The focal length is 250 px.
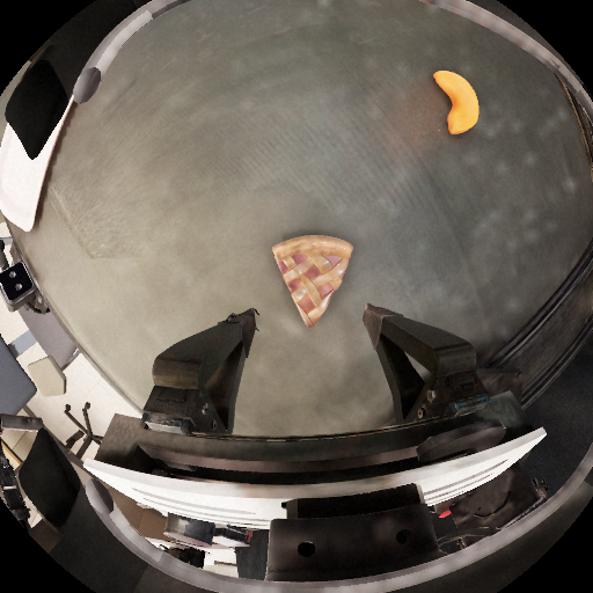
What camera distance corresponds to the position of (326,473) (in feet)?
0.238

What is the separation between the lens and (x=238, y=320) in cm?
12.7

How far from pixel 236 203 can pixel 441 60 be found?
232mm

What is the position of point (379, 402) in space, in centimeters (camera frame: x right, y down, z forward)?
(9.1, 11.6, 24.2)

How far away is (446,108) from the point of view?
0.139 meters

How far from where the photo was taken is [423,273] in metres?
0.192

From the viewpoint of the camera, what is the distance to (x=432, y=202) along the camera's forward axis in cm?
17.0

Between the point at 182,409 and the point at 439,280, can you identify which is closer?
the point at 182,409

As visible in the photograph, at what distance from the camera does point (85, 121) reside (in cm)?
12.7

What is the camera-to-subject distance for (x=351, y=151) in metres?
0.157

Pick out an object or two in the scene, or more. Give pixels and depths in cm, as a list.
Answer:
- orange fruit slice (456, 85): 11.8 cm
- brown triangular wedge (307, 271): 17.4 cm

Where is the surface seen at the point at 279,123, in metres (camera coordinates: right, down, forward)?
(-0.012, -0.126, 0.148)

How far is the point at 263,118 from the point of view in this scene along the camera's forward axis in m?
0.146

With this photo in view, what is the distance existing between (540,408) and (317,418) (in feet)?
1.494

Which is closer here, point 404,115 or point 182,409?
point 182,409

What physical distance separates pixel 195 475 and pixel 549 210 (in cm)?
38.9

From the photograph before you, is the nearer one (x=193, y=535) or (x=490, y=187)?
(x=490, y=187)

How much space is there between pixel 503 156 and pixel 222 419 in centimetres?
30.8
